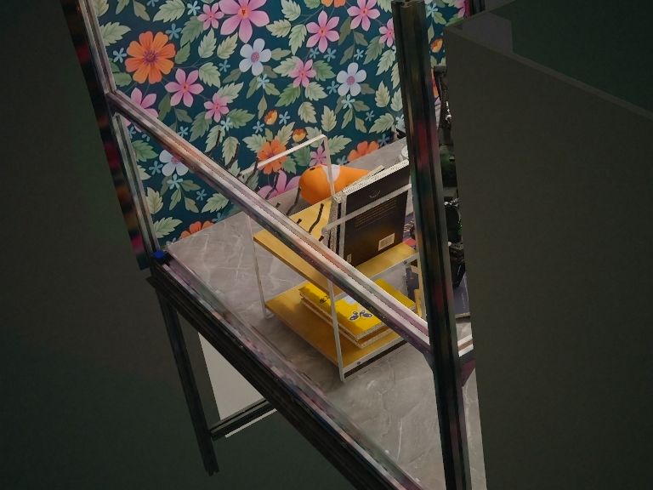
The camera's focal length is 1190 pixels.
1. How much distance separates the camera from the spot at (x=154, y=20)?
Depth: 2.61 m.
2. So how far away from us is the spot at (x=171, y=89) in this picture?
I'd estimate 2.70 m.
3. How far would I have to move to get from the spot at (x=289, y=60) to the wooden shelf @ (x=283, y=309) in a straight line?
Estimated: 0.70 m.
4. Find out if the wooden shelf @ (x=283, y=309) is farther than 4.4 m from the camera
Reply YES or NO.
NO.
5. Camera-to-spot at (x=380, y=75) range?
Somewhere near 3.03 m.
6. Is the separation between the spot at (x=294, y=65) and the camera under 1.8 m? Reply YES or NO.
NO.
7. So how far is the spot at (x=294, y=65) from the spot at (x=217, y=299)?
roughly 0.63 m
